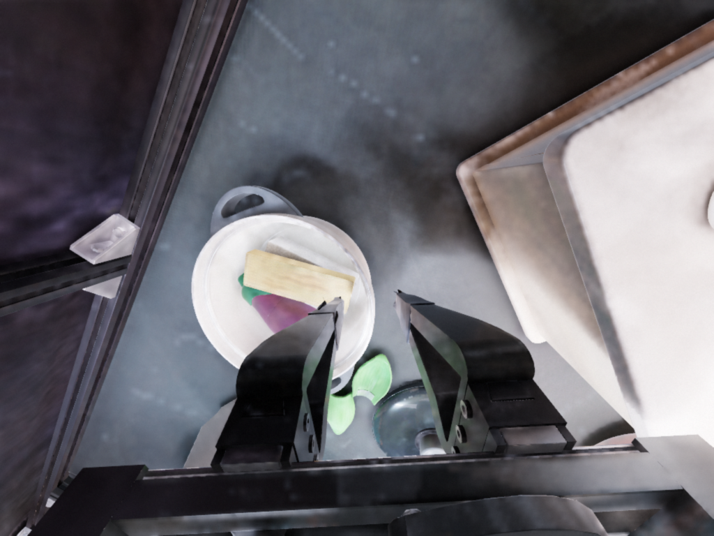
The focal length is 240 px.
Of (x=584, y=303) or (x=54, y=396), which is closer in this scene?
(x=584, y=303)

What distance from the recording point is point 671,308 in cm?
7.1

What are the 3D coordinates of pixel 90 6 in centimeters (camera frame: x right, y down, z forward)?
(-12.4, -12.1, 11.2)

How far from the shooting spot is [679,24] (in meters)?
0.13

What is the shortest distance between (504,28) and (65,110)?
0.24 m

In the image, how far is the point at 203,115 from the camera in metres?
0.17

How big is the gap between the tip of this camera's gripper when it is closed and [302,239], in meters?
0.08

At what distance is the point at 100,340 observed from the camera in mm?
230

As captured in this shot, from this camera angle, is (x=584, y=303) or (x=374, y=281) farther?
(x=374, y=281)

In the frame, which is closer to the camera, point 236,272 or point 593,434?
point 236,272

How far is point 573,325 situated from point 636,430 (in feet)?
0.14

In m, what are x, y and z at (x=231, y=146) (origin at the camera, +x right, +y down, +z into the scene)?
(-0.092, -0.089, 0.176)

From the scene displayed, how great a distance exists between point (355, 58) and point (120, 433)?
478 millimetres

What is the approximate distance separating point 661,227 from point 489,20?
14.9 cm

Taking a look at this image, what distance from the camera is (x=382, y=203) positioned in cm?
17.6

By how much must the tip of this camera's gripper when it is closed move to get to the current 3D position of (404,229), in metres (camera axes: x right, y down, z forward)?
(0.029, -0.048, 0.032)

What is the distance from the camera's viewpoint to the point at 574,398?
210 millimetres

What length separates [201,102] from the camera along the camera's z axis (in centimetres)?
16.4

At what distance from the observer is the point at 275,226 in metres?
0.19

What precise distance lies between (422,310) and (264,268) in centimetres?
10.8

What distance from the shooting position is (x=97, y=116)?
140 millimetres

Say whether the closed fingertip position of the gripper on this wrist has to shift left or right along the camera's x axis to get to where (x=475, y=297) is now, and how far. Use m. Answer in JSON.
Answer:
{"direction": "right", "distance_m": 0.087}

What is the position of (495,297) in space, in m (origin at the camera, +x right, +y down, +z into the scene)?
(0.109, 0.023, 0.189)

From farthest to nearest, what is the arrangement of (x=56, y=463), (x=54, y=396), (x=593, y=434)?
1. (x=56, y=463)
2. (x=54, y=396)
3. (x=593, y=434)

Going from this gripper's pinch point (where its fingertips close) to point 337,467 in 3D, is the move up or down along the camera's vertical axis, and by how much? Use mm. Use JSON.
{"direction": "down", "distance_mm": 29}

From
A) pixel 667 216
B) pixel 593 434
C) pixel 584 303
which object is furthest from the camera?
pixel 593 434

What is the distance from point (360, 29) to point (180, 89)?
0.385 feet
